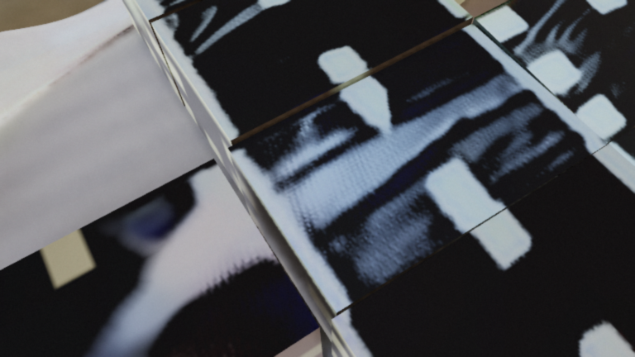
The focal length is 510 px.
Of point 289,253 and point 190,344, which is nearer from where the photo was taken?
point 190,344

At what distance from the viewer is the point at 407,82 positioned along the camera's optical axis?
368 mm

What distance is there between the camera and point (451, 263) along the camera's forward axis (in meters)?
0.301

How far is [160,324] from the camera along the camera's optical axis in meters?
0.290

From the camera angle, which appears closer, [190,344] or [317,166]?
[190,344]

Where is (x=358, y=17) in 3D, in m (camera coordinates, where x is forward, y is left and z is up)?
(0.397, -0.032, 0.125)

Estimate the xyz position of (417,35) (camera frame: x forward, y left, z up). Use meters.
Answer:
(0.387, -0.075, 0.109)

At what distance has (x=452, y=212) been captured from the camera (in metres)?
0.318

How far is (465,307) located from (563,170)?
0.379 feet

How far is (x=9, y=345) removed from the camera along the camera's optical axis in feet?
0.941

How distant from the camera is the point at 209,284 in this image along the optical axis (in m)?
0.301

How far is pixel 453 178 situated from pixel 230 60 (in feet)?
0.600

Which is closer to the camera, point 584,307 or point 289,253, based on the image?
point 584,307

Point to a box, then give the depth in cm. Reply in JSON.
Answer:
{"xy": [451, 168], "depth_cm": 33.3}

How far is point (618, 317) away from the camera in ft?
0.932

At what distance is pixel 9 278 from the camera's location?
1.005 feet

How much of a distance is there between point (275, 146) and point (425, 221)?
0.362 feet

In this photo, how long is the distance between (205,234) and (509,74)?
0.241 metres
